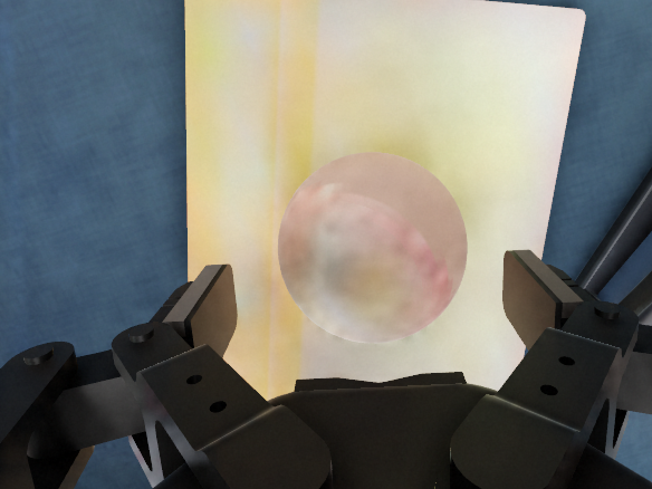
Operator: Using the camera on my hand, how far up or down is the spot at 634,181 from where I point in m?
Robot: 0.022 m up.
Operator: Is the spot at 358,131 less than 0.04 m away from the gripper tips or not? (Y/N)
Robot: N.
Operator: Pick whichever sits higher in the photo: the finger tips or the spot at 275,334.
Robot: The finger tips.
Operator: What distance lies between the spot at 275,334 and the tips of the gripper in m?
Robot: Approx. 0.070 m.
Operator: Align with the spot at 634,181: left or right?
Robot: Right.
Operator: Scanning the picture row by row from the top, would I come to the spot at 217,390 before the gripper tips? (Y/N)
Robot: N.
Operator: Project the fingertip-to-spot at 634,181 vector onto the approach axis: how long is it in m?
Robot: Approx. 0.046 m.
